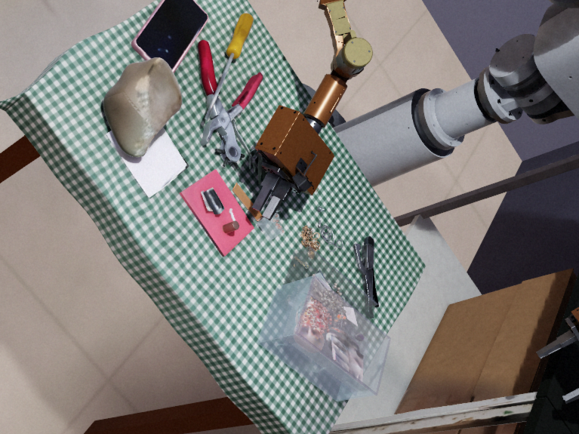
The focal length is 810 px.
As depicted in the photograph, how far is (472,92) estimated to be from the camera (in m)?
1.651

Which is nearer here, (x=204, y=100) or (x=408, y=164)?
(x=204, y=100)

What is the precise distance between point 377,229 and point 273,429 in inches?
18.63

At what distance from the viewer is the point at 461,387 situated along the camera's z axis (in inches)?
79.24

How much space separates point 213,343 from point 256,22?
2.046 ft

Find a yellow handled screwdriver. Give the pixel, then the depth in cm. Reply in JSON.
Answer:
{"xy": [238, 41], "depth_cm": 142.7}

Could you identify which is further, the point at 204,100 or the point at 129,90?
the point at 204,100

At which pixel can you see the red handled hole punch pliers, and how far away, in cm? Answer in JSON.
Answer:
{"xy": [217, 124], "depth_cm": 135.0}

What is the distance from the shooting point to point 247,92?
141.9 cm

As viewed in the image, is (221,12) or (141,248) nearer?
(141,248)

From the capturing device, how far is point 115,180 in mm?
1201

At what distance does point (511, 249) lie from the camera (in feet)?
9.901

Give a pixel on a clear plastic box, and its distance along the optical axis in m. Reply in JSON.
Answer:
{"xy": [348, 359], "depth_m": 1.307}

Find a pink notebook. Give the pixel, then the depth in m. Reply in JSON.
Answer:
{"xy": [194, 194], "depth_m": 1.291}

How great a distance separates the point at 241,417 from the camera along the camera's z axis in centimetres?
146.8

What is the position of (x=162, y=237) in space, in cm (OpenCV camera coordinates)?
(-19.4, 3.1, 123.3)

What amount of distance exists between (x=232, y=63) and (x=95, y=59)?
11.27 inches

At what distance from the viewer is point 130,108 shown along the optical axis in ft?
3.839

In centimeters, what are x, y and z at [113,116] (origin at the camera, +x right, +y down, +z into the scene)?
(-26.0, -14.8, 119.0)

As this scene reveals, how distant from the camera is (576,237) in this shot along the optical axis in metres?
2.806

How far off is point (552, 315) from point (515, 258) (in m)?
0.954

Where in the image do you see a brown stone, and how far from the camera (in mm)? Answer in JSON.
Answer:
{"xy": [152, 102], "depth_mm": 1179}
